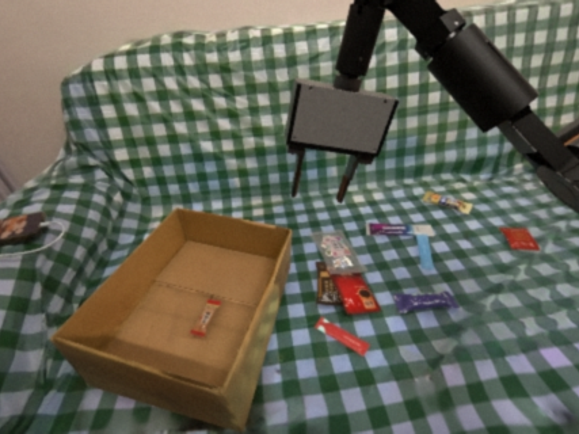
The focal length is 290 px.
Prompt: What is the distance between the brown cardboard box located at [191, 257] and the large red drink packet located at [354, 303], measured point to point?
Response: About 359 mm.

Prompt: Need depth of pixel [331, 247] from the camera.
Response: About 656 mm.

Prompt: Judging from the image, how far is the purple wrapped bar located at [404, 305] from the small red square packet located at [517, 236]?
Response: About 340 mm.

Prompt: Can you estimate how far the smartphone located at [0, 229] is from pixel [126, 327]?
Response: About 311 mm.

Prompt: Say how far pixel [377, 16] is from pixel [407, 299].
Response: About 454 mm.

